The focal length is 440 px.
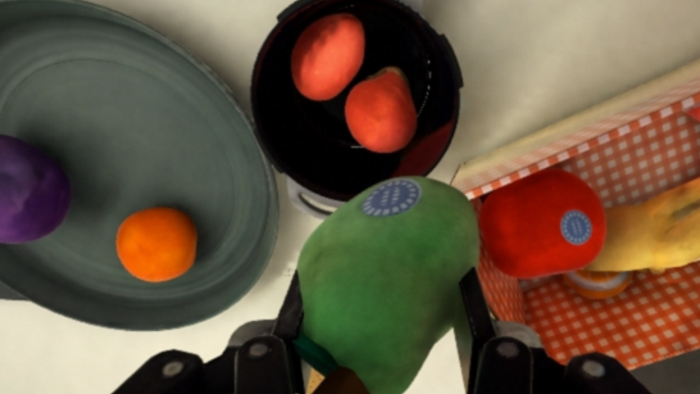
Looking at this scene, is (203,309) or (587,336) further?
(203,309)

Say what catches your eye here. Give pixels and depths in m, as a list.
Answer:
- green plush toy (377, 316): 0.110 m
- yellow plush toy (680, 236): 0.281 m
- orange plush toy (155, 253): 0.327 m
- pink red plush toy (336, 64): 0.265 m

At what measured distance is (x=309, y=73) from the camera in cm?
27.0

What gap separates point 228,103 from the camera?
0.322 m

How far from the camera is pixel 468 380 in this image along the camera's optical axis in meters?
0.115

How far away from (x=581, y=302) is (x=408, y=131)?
0.201 meters

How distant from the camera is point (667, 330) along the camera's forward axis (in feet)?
0.948

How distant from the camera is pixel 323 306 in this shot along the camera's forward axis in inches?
4.56

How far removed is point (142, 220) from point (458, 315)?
0.901ft

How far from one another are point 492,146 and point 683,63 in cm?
14.0

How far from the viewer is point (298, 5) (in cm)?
22.6

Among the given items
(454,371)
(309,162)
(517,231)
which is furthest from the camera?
(454,371)

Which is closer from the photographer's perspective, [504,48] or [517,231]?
[517,231]

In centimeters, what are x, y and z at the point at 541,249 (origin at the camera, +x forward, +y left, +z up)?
(26.8, -12.1, -3.3)

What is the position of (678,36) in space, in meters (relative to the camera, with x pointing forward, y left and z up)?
(0.288, -0.223, 0.108)

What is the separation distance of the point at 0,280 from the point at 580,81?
1.510ft

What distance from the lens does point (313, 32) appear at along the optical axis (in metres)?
0.267

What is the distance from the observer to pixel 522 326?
116 millimetres
